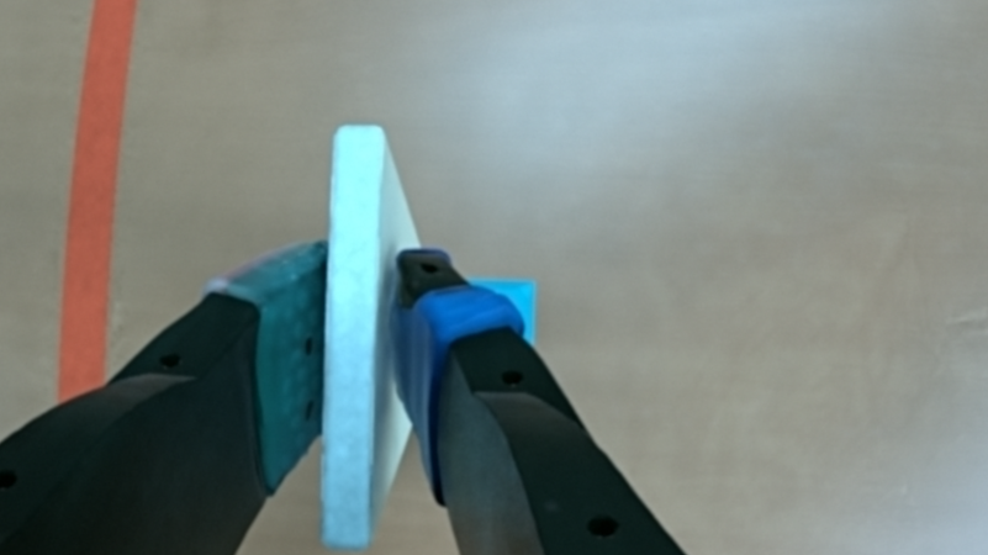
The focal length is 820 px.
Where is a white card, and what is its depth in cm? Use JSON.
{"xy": [366, 421], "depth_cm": 9.0}
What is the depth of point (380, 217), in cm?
9.2
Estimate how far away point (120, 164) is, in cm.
29.7
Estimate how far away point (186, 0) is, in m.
0.305
